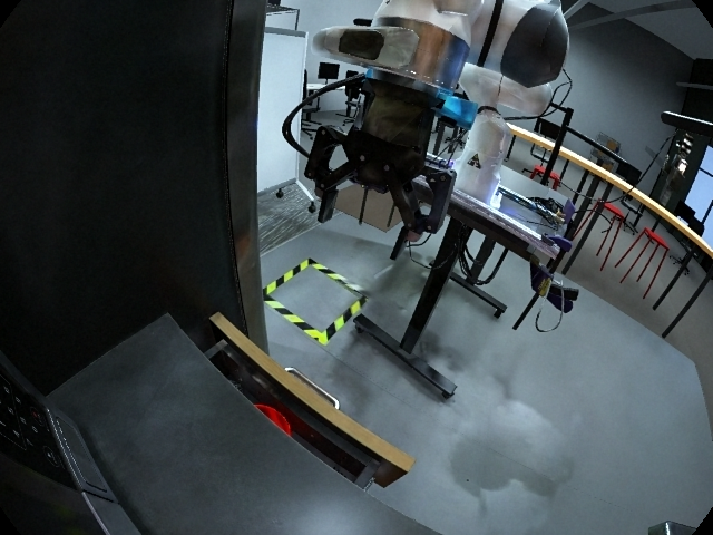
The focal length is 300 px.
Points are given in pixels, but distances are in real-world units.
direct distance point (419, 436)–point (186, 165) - 1202 mm
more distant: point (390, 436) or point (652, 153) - point (390, 436)
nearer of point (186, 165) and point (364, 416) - point (186, 165)
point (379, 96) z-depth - 209 mm
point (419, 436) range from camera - 1053 mm
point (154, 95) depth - 198 mm
